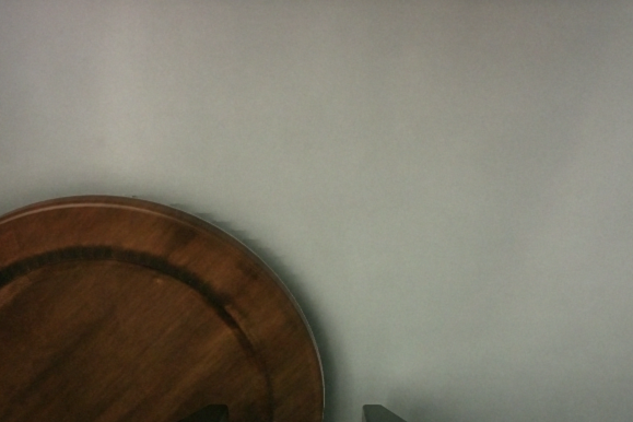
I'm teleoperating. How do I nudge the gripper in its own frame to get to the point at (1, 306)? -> left by 6.1 cm; up by 2.3 cm; forward by 0.7 cm
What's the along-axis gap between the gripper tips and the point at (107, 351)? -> 0.7 cm
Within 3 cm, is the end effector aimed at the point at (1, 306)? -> no
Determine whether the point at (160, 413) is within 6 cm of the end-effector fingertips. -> yes
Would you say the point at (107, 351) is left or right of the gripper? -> left
